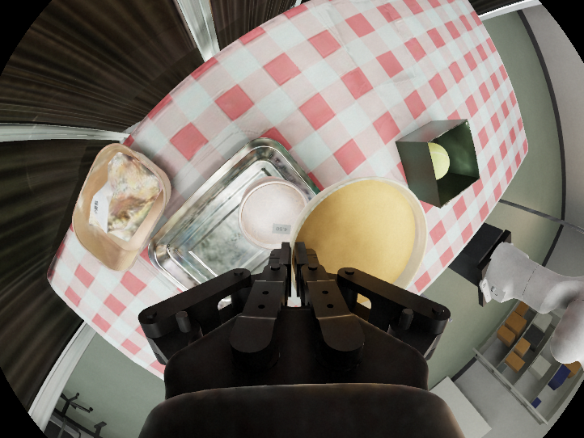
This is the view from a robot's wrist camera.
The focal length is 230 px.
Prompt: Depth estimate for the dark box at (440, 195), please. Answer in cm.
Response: It's roughly 30.7 cm from the lens.

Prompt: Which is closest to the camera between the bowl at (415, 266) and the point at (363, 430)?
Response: The point at (363, 430) is nearer the lens.

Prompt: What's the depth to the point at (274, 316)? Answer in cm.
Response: Depth: 7.0 cm.

